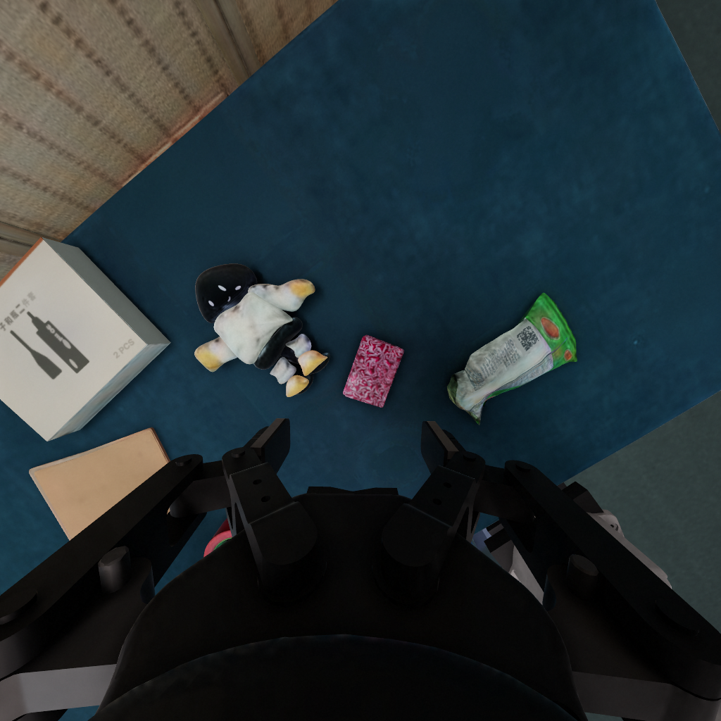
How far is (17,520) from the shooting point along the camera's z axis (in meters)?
0.37

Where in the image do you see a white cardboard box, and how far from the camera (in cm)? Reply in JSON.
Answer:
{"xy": [56, 301], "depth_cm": 28.7}

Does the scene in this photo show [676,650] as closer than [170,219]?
Yes

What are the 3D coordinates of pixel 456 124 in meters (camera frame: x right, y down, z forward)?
(0.121, -0.296, 0.291)

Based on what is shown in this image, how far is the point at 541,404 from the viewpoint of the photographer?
13.38 inches

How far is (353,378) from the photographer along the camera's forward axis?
320 millimetres

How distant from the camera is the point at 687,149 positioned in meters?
0.29

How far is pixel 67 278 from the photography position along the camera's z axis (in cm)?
28.4

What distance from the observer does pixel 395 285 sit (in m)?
0.32

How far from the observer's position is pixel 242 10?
34.8 centimetres

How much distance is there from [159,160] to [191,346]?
0.794ft

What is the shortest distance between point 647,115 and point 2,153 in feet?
2.67

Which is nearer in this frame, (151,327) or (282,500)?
(282,500)

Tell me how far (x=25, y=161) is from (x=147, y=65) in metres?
0.21

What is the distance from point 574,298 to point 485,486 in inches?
14.18

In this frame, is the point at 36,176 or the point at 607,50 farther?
the point at 36,176

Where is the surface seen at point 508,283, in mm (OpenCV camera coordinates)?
(202, -105, 317)

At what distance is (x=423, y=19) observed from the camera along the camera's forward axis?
276 millimetres
